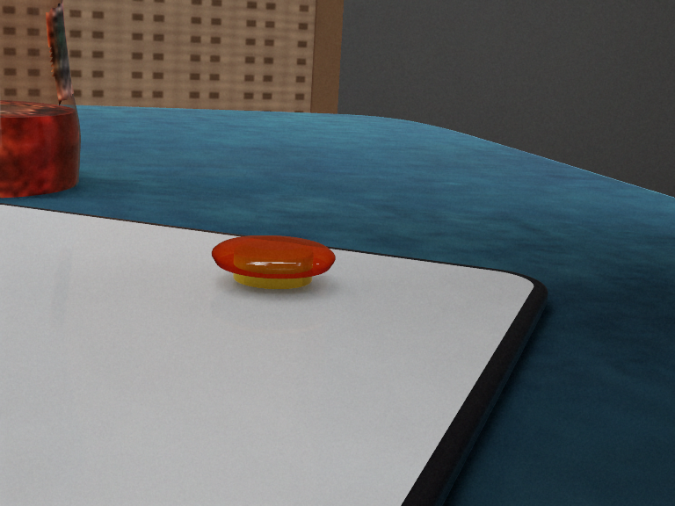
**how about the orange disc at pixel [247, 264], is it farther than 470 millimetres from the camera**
nope

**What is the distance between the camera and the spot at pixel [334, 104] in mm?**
1098

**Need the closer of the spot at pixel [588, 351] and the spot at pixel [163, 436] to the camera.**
spot at pixel [163, 436]

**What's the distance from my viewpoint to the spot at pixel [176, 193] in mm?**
361

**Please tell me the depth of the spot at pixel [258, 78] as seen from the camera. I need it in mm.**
1049

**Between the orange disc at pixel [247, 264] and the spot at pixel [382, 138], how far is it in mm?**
373

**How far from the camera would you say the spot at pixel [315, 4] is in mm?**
1062

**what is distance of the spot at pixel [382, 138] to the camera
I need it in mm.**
576

